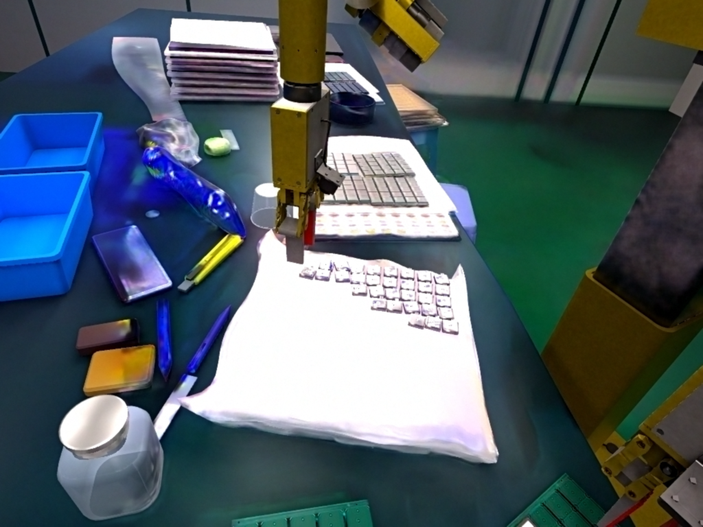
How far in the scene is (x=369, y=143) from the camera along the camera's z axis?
1.10 metres

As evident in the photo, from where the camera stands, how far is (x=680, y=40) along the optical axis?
0.48 metres

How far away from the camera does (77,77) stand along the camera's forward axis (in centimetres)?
133.9

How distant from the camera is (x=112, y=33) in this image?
181.6 cm

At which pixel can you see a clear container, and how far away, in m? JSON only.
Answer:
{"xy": [98, 471], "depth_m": 0.344}

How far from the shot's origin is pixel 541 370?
566 mm

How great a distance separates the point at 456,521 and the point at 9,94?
4.871ft

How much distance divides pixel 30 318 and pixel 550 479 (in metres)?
0.66

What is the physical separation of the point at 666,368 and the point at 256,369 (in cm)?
66.8

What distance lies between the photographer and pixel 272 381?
47.7 centimetres

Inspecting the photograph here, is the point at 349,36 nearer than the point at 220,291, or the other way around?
the point at 220,291

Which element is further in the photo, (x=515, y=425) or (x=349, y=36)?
(x=349, y=36)

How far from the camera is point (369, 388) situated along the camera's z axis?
1.575 feet

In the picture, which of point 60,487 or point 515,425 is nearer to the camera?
point 60,487

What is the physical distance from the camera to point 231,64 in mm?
1195

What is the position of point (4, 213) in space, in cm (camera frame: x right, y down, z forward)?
(-58.8, -8.5, 72.1)

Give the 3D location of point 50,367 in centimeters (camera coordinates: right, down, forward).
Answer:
(-35.9, 12.4, 50.8)

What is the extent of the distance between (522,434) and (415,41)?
551 mm

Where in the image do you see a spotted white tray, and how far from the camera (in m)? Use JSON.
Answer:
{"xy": [395, 231], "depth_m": 0.787}
